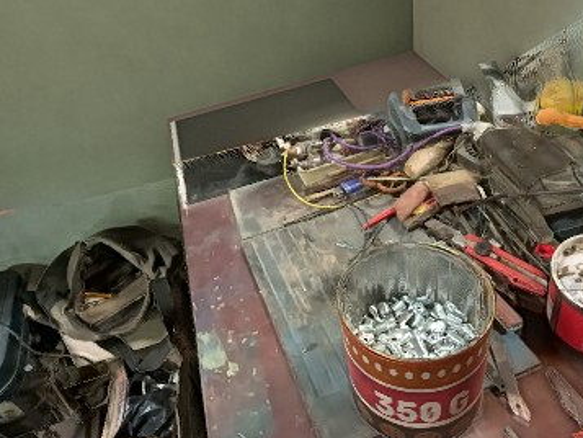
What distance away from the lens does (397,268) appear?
538 mm

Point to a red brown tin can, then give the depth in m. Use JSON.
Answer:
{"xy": [430, 415], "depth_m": 0.462}

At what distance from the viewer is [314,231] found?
0.796 metres

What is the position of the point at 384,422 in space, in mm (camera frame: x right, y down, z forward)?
(97, 211, 496)

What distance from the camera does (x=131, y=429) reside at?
1164mm

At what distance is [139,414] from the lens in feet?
3.952

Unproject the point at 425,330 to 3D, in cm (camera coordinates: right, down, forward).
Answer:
(14.9, 12.4, 53.1)

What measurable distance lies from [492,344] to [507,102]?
0.468m

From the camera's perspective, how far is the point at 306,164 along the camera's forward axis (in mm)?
899

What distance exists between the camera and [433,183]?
2.561 ft

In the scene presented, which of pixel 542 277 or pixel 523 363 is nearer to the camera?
pixel 523 363

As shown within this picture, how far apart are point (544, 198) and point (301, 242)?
14.27 inches

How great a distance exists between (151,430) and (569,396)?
0.973 m

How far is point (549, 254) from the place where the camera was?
0.645 metres

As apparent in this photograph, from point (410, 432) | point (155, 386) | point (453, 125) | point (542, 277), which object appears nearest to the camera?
point (410, 432)

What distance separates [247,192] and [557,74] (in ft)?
1.777

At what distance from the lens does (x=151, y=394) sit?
4.116 feet

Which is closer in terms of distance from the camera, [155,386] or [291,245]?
[291,245]
